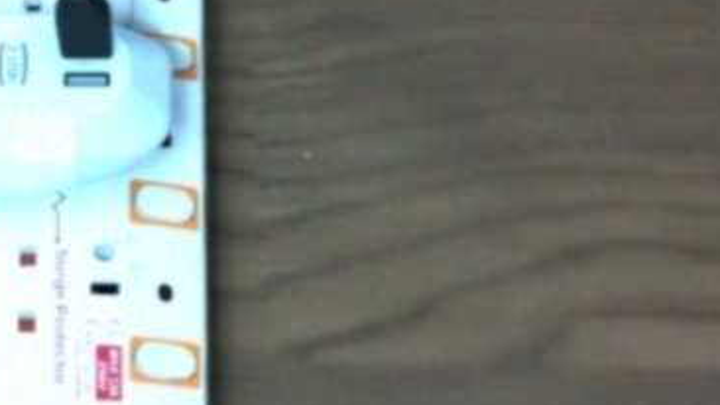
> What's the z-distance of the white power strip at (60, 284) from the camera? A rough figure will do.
The white power strip at (60, 284) sits about 44 in away.
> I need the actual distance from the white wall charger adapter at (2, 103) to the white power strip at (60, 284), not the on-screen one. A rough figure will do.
2 in
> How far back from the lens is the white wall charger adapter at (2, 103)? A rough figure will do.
44 in from the camera.
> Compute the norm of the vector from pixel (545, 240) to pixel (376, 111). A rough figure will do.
Roughly 3 in.
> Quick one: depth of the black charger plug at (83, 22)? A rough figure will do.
Estimated at 44 in.
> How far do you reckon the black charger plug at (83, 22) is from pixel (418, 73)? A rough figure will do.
About 5 in.
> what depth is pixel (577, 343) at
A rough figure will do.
It's 46 in away.
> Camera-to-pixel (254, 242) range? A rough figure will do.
I'd say 46 in.
